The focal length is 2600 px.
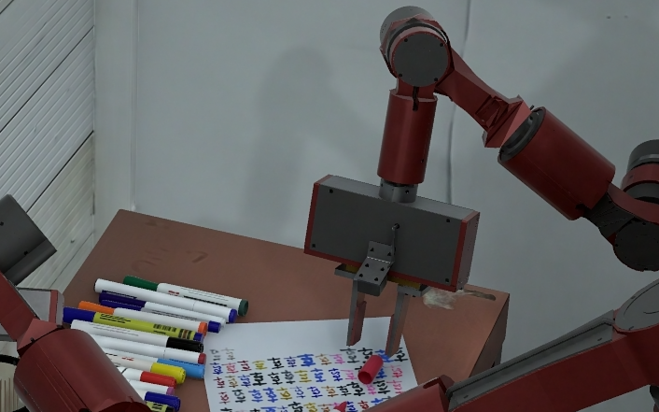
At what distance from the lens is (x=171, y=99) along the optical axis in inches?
129.71

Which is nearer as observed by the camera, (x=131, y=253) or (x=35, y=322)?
(x=35, y=322)

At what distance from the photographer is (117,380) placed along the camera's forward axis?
6.286 feet

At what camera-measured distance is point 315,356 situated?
263.0cm

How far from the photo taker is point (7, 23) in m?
2.962

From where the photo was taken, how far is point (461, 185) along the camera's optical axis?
3.226 metres

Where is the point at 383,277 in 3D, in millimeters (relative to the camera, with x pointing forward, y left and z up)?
(2515, -52, -69)

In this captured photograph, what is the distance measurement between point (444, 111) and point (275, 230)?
30.3cm

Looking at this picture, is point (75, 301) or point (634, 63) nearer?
point (75, 301)

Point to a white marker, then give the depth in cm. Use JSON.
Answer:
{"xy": [217, 301], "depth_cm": 268.3}

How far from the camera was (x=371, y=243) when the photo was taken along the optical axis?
2.535 m

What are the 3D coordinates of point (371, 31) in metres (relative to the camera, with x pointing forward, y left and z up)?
(3.158, -0.052, 0.212)

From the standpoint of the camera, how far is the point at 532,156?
2.540 meters

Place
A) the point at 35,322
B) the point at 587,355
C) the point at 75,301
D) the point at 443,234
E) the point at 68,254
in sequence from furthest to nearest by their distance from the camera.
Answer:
the point at 68,254
the point at 75,301
the point at 443,234
the point at 35,322
the point at 587,355

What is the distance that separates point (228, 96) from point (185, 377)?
0.744 meters

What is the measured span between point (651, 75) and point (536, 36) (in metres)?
0.143

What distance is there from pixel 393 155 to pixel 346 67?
2.292 ft

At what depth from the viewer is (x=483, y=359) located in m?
2.672
